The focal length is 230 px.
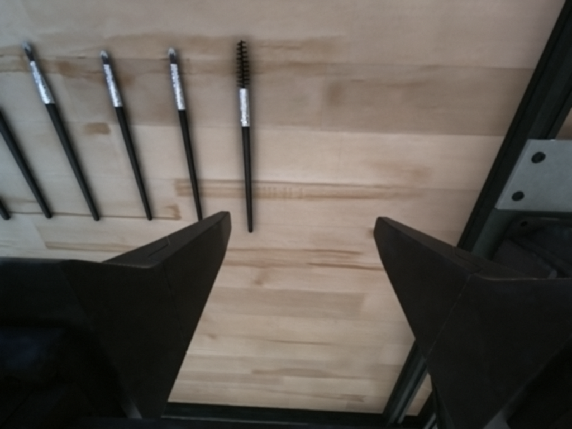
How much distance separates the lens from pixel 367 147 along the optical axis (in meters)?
0.19

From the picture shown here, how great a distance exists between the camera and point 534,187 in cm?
17.3

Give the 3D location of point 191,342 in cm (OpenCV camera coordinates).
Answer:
(-13.1, 17.8, 31.4)

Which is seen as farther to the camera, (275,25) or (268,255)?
(268,255)

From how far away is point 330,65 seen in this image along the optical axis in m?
0.16

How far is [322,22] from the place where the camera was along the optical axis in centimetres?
15.1

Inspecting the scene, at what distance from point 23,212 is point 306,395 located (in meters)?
0.45

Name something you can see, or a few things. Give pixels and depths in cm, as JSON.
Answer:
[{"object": "thin makeup brush", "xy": [9, 136], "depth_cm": 18.9}]

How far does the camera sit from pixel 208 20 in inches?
6.02

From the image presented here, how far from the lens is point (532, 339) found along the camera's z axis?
4.5cm

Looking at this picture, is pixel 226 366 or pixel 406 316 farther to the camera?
pixel 226 366

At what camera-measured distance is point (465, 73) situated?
16.1cm

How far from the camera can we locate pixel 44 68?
6.67 inches

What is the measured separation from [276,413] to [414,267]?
0.45 meters

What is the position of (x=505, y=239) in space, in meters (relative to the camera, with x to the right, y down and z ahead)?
(0.179, 0.020, 0.184)

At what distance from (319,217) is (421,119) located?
0.374 feet

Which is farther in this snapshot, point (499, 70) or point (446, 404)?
point (499, 70)

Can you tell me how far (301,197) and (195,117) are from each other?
11.1 centimetres
